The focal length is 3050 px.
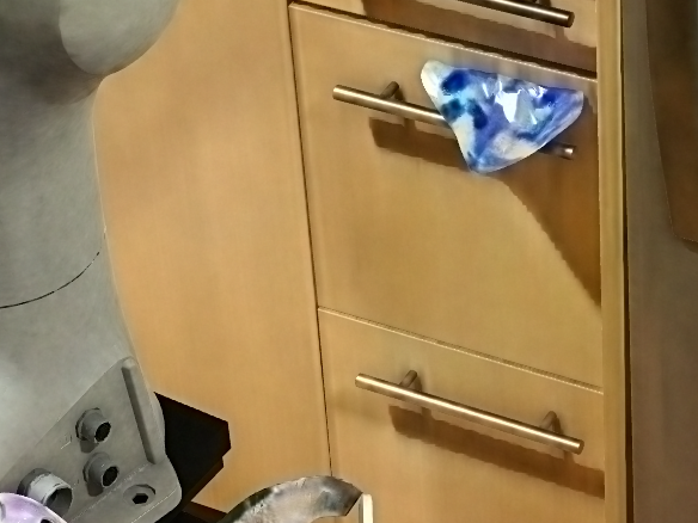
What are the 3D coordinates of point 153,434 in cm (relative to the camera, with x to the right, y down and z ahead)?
(-10.1, 8.9, 157.4)

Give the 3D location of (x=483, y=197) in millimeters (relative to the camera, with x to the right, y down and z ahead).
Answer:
(105, -50, 2375)

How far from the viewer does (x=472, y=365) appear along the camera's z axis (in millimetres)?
2493

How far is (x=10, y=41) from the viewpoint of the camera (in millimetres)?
1349

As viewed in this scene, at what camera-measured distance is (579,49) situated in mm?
2240

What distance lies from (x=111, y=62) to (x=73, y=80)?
0.078 ft

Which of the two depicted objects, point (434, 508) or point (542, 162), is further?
point (434, 508)

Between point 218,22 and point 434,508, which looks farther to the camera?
point 434,508

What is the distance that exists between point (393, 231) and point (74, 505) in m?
0.921

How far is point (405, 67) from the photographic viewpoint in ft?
7.651

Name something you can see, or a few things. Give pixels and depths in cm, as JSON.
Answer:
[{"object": "blue patterned cloth", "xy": [538, 114], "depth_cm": 227.1}]

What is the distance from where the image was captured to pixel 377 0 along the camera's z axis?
230.8 cm

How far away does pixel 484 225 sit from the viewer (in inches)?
94.19

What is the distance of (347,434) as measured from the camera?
261.8cm

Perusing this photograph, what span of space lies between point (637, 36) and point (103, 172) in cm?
72.7

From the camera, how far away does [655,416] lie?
216.4 centimetres

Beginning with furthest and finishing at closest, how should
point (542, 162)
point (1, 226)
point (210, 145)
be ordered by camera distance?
point (210, 145), point (542, 162), point (1, 226)

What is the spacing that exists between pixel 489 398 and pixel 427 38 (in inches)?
13.77
